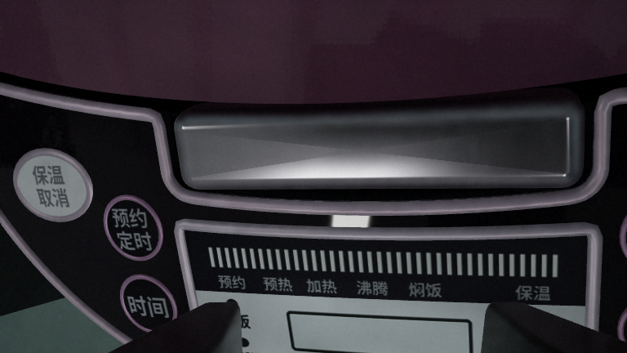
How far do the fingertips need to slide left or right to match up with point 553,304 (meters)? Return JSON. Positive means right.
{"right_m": 0.04}

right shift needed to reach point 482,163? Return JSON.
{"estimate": true}

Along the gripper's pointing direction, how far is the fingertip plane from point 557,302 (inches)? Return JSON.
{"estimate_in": 2}

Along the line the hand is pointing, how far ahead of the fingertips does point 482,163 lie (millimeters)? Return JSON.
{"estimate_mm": 49}

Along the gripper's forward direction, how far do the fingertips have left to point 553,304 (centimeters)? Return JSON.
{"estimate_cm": 5}

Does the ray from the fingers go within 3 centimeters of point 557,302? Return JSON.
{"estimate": false}

